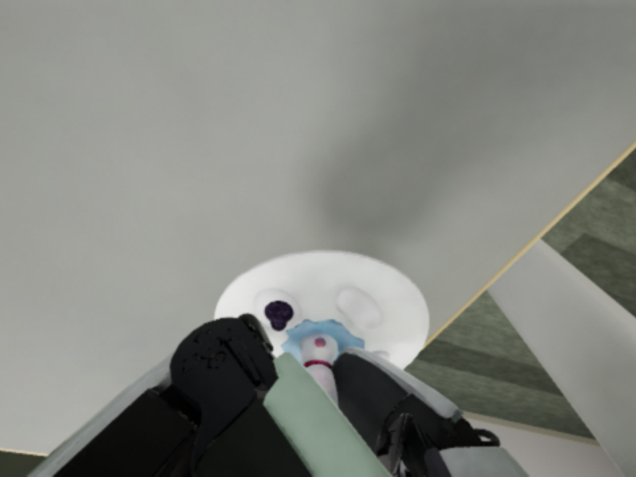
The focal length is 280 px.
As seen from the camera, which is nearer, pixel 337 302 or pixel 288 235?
pixel 337 302

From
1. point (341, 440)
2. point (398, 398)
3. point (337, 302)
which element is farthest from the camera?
point (337, 302)

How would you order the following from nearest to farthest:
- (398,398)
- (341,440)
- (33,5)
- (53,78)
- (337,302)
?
1. (341,440)
2. (398,398)
3. (337,302)
4. (33,5)
5. (53,78)

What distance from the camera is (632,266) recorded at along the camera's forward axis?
137.3 centimetres

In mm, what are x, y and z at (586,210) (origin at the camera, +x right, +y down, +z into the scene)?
(1068, -114, 1185)

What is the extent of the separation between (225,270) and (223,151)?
12.1 centimetres

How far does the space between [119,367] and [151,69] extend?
0.38m

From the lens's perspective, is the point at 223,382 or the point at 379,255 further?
the point at 379,255

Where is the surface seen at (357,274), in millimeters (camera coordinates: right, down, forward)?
(16, 15, 119)

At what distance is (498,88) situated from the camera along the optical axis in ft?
0.64

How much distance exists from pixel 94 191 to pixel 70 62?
93 mm

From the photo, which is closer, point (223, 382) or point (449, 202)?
point (223, 382)

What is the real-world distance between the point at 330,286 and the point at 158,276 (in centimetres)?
23.0

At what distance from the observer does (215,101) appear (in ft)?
0.62

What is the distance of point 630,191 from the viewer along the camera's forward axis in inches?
45.08

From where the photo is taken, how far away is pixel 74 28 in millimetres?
163

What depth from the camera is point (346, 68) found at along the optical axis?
18.3 centimetres

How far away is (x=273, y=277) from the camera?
0.390 ft

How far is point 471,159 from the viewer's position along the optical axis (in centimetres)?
22.2

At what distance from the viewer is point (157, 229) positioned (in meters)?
0.25

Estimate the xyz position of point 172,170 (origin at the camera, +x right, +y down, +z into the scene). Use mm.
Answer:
(-115, -54, 216)

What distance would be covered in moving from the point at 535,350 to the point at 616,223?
1043 mm

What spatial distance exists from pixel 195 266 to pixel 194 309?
6.4 centimetres
